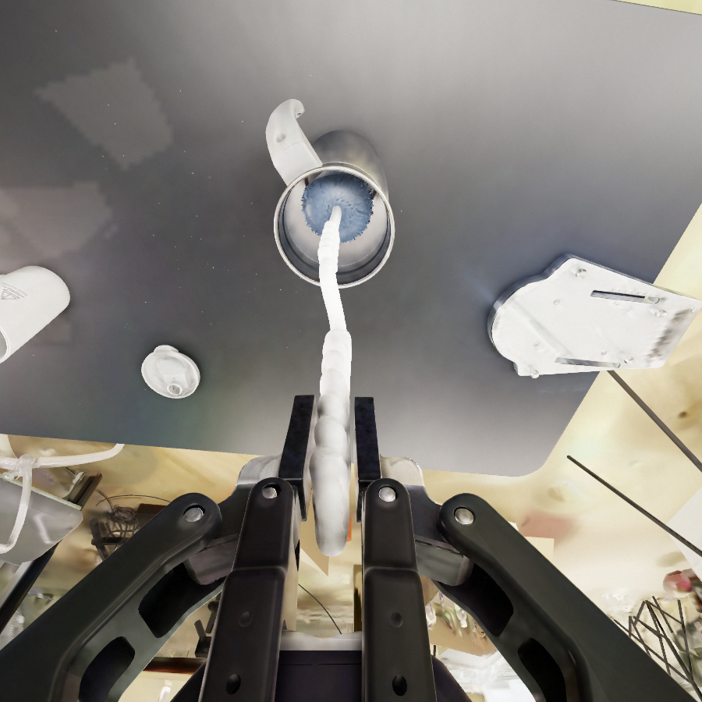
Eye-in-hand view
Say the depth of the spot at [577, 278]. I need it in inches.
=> It's 19.8in away.
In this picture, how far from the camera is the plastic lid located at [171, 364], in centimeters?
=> I'd say 59.2cm.
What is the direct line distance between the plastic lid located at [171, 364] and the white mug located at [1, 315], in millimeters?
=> Approximately 210mm.
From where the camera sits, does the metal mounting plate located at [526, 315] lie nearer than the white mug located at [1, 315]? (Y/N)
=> N
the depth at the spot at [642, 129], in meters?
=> About 0.428m from the camera.
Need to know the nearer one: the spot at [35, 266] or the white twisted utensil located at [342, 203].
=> the white twisted utensil located at [342, 203]
